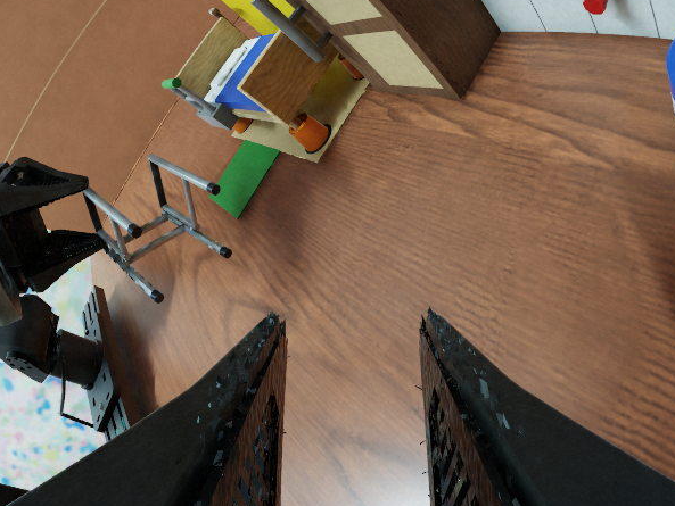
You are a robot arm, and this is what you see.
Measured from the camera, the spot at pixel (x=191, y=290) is 47.5 cm away.
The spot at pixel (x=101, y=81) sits 85.3 cm from the camera.
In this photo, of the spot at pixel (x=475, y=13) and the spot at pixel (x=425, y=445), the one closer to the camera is the spot at pixel (x=425, y=445).
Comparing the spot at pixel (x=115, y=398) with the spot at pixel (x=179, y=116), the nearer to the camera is the spot at pixel (x=115, y=398).
